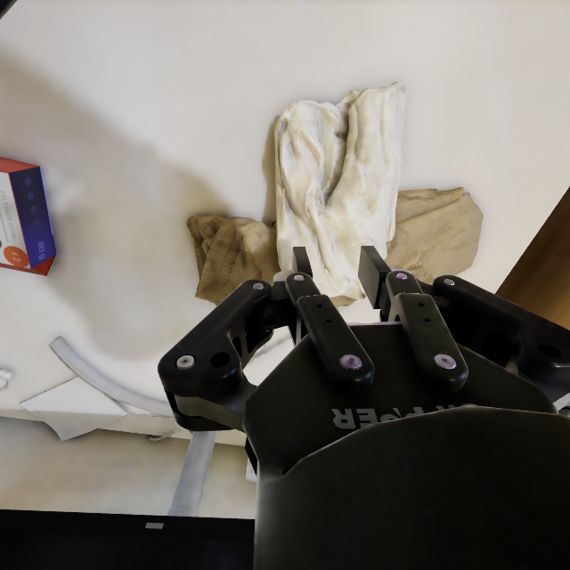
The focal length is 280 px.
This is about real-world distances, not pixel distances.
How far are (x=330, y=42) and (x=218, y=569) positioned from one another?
506 mm

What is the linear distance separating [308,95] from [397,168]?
11.4 cm

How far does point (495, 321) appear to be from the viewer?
105 millimetres

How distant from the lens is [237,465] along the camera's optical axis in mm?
560

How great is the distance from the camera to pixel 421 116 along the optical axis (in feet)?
0.926

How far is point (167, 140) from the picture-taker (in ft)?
0.965

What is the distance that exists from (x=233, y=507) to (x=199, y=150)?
57.1cm

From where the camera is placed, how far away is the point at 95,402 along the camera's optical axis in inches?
19.73

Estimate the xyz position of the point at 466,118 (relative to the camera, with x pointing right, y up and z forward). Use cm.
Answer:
(18.1, 16.6, 28.3)

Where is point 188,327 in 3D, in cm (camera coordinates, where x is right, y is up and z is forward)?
(-14.4, -6.3, 42.1)

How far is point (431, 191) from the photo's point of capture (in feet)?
1.025

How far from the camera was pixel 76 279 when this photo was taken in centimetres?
38.0

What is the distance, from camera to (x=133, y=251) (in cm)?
35.9

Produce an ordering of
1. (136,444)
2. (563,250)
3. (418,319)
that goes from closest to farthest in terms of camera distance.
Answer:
(418,319) < (563,250) < (136,444)

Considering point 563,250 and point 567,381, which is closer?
point 567,381

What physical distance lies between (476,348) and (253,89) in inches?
11.24

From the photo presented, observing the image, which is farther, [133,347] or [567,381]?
[133,347]
